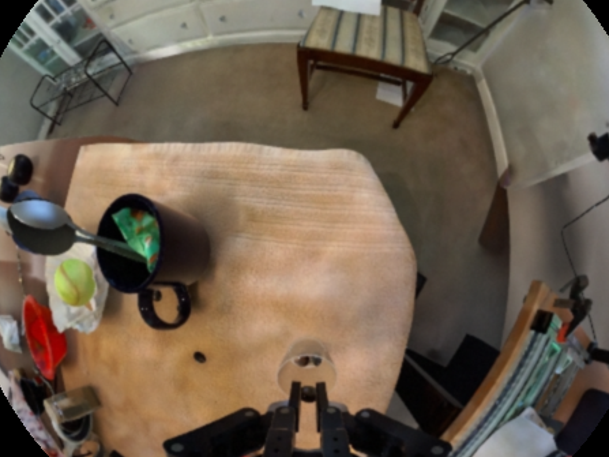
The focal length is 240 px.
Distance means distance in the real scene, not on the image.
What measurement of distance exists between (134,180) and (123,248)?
13.1 cm

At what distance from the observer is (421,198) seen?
1.050 meters

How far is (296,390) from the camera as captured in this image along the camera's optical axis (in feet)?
0.450

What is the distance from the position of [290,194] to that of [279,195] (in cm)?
1.2

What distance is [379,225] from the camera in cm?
24.7

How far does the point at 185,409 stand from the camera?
0.225m

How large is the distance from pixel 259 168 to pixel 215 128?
1038mm

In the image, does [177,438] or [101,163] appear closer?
[177,438]

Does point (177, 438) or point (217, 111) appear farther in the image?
point (217, 111)

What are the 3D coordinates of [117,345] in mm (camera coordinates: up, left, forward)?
(-162, 257, 236)

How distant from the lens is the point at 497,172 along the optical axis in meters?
1.062

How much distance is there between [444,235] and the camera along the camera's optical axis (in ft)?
3.372

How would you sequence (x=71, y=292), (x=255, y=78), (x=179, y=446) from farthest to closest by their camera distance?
(x=255, y=78) → (x=71, y=292) → (x=179, y=446)

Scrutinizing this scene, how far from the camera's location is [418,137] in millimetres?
1087

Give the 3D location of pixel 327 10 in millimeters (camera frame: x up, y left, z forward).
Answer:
(866, -86, 684)

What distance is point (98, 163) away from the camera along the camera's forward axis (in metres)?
0.270

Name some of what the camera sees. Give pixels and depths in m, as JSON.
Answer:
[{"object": "black mug", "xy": [184, 265], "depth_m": 0.194}, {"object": "metal spoon", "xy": [52, 212], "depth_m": 0.116}, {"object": "red bowl", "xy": [60, 334], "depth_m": 0.225}, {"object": "chair", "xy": [379, 42], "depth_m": 0.656}]

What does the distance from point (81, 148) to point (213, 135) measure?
0.895m
